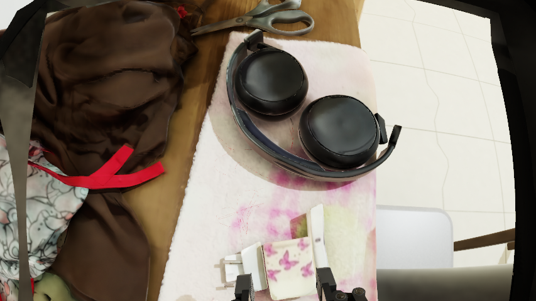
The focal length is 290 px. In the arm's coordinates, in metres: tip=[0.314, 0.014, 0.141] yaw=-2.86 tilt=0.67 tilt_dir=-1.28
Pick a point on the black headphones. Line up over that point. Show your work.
Black headphones: pixel (333, 117)
Going straight down, the gripper lands at: (283, 276)
Gap right in the picture ≈ 0.055 m
Gap up in the picture ≈ 0.126 m
Picture right, in the arm's axes = (cos(yaw), sin(yaw)) = (cos(-2.86), sin(-2.86)) = (-0.961, -0.278)
Picture up, in the arm's axes = (-sin(yaw), cos(yaw)) = (0.278, -0.961)
Move = gap right * picture right + gap up * picture up = 0.055 * (-0.961, -0.278) + 0.126 * (0.278, -0.961) = (-0.018, -0.136) m
Target = tip + move = (0.314, 0.014) + (-0.018, -0.136) = (0.296, -0.122) m
Length of the move = sqrt((-0.018)^2 + (-0.136)^2) = 0.137 m
Lined up to begin with (within 0.02 m)? 0.137 >= 0.02, so no
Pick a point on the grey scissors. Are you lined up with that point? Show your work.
Grey scissors: pixel (257, 13)
Going straight down, the gripper lands at: (283, 276)
Gap right in the picture ≈ 0.000 m
Gap up in the picture ≈ 0.291 m
Picture right, in the arm's axes = (cos(yaw), sin(yaw)) = (cos(-2.86), sin(-2.86)) = (-0.961, -0.278)
Picture up, in the arm's axes = (-sin(yaw), cos(yaw)) = (0.278, -0.961)
Move = gap right * picture right + gap up * picture up = 0.000 * (-0.961, -0.278) + 0.291 * (0.278, -0.961) = (0.081, -0.280) m
Target = tip + move = (0.314, 0.014) + (0.081, -0.280) = (0.395, -0.266) m
Length of the move = sqrt(0.081^2 + (-0.280)^2) = 0.291 m
Lined up (within 0.02 m)? 0.291 >= 0.02, so no
